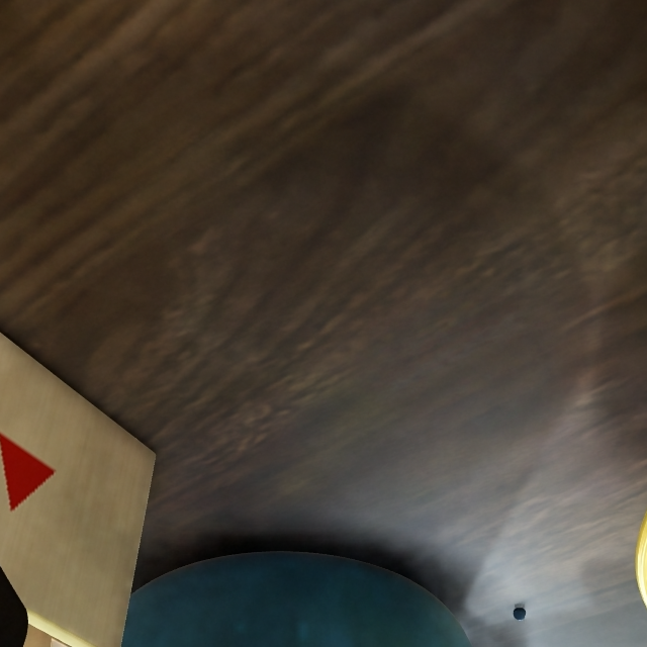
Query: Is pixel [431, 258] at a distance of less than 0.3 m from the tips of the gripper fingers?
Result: Yes
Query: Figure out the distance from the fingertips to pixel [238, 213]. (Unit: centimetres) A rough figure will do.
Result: roughly 15 cm
